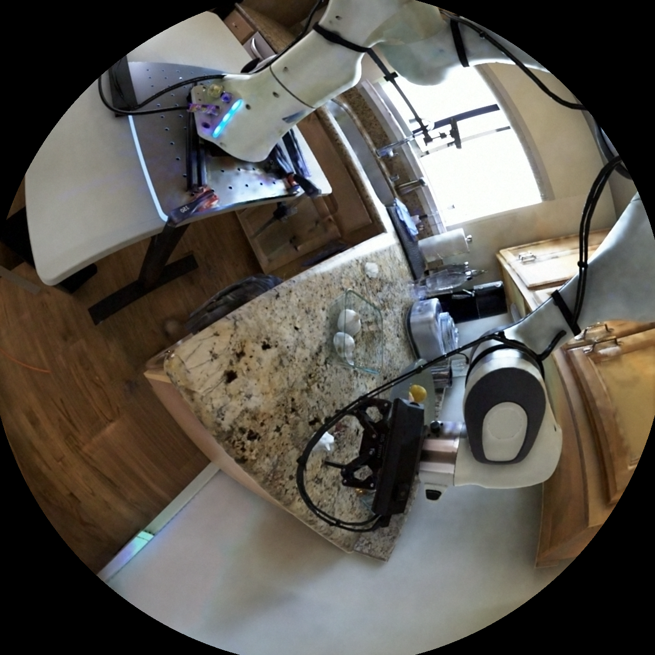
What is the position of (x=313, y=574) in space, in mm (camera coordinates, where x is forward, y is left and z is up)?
(379, 38, -676)

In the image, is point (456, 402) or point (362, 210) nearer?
point (456, 402)

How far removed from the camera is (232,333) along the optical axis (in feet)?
1.041

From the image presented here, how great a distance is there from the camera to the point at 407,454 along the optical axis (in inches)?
8.33

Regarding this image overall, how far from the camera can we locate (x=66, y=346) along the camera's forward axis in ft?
1.788

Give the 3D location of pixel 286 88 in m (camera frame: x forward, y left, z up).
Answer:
(0.196, 0.056, 0.326)

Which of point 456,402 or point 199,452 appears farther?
point 199,452

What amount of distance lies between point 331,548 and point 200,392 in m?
0.602

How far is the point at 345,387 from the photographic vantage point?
506 mm

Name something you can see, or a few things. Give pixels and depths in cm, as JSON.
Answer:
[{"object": "black ribbed drying mat", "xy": [416, 256], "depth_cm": 115.7}, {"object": "wooden cabinet door", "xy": [555, 267], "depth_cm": 61.5}, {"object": "paper towel roll", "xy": [455, 245], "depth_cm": 114.9}, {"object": "clear container", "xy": [371, 355], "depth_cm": 54.1}]

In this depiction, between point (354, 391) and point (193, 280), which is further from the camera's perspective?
point (193, 280)

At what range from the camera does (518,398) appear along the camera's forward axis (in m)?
0.148

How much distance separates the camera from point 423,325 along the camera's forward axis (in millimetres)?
792

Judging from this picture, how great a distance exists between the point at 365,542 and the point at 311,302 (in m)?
0.630

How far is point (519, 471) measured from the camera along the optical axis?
0.156 metres

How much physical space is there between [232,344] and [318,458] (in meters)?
0.274

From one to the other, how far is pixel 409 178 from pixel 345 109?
61.0 centimetres

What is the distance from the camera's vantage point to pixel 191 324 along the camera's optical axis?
0.707 m
